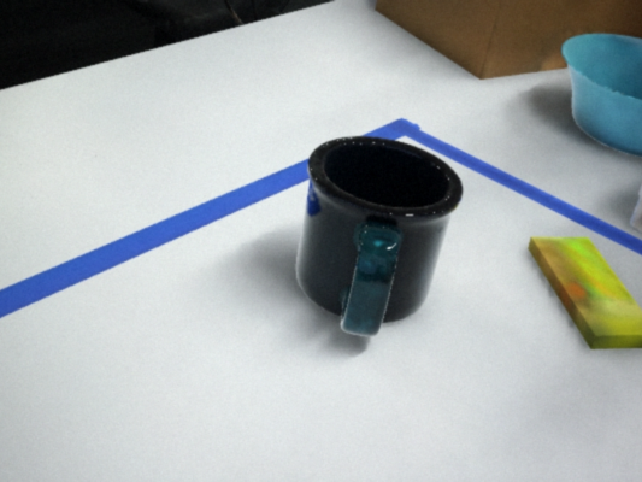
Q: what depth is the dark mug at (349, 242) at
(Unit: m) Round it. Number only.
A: 0.66
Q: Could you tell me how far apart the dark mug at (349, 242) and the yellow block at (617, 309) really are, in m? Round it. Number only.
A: 0.21
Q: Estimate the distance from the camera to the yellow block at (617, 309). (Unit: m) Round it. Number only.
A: 0.73
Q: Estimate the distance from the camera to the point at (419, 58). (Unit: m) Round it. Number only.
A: 1.11
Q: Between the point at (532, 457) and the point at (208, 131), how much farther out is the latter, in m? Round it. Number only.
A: 0.28
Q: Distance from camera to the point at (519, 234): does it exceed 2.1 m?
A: No.
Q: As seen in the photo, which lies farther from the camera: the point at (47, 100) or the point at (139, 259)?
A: point at (47, 100)
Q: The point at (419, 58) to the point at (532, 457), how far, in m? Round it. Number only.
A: 0.60
